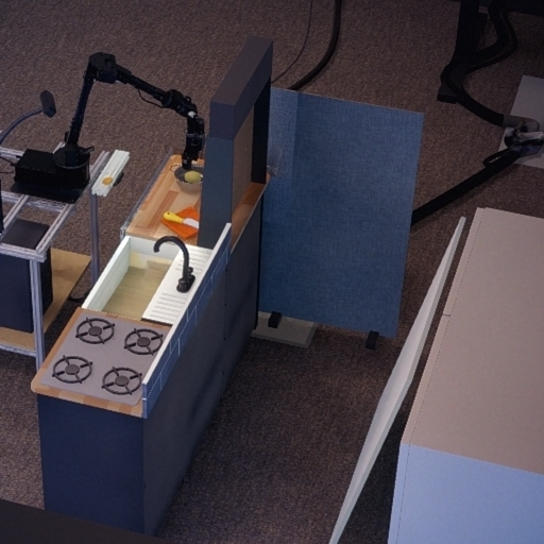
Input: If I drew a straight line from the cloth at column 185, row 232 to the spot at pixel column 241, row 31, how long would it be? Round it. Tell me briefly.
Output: Just about 2.1 meters.
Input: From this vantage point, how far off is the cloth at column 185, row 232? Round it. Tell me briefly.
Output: Looks like 4.2 meters.
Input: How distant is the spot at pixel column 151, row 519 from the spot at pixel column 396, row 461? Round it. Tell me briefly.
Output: About 0.7 meters, straight-line.
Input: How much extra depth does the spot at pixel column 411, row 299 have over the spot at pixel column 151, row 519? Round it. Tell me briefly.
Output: 0.9 meters, approximately.
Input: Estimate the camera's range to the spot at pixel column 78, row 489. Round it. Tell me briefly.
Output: Close to 3.9 meters.
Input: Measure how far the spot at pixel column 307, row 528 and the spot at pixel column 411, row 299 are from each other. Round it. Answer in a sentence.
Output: It's about 1.0 meters.
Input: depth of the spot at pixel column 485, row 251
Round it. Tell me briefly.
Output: Somewhere near 3.9 meters.
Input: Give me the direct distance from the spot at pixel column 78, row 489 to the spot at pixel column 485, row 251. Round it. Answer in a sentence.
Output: They're about 1.1 meters apart.
